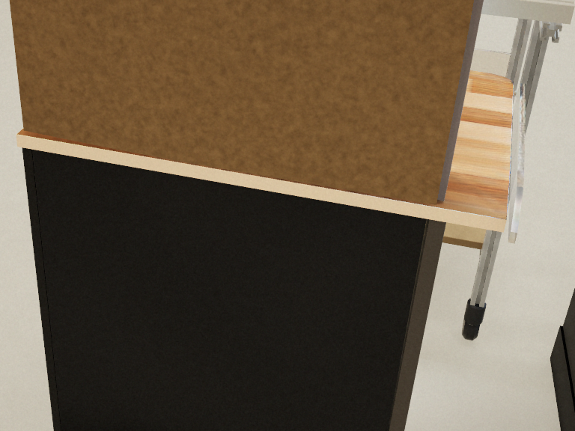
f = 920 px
the depth at the surface at (x=560, y=407) in inches?
49.9
the depth at the surface at (x=268, y=418) in inches?
34.1
the depth at the surface at (x=295, y=181) in inches?
28.1
the depth at the surface at (x=128, y=373) in inches?
34.4
